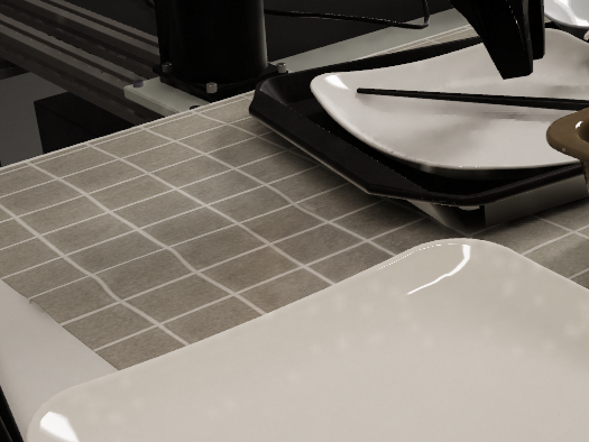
Input: What is the distance between the surface at (324,286) and the surface at (551,395), measured point to point? (in centimeters)
Output: Estimated: 24.9 centimeters.
Input: camera to the surface at (509,277) distance pls
(in centimeters)
Output: It's 52.7 centimeters away.
Input: Which of these two is further from the camera: the surface at (477,91), the surface at (324,286)?
Output: That would be the surface at (477,91).
